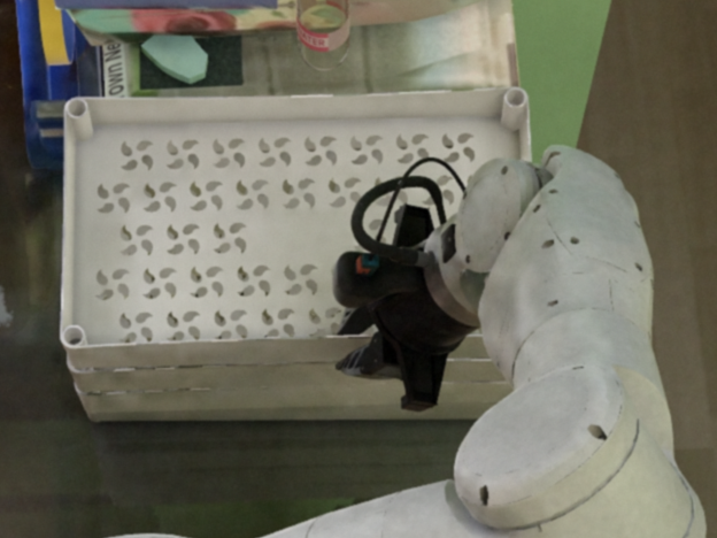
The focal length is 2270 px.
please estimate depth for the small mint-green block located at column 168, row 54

About 1.81 metres.

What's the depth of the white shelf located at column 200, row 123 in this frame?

About 1.76 metres.

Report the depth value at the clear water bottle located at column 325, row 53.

About 1.79 metres.

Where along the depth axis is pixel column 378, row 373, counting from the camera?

About 1.60 metres.

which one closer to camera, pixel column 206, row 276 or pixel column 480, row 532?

Pixel column 480, row 532.

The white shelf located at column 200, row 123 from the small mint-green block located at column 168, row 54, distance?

About 0.08 metres.

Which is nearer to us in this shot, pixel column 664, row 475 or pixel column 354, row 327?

Pixel column 664, row 475.

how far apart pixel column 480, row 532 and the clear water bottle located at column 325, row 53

About 0.70 metres.

